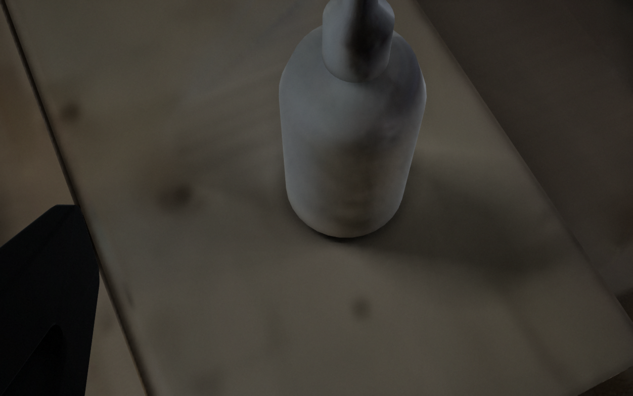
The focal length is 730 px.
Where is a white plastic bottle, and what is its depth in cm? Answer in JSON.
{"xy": [347, 84], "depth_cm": 17.9}
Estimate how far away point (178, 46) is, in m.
0.277
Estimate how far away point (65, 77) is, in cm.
27.1
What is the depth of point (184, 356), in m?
0.226
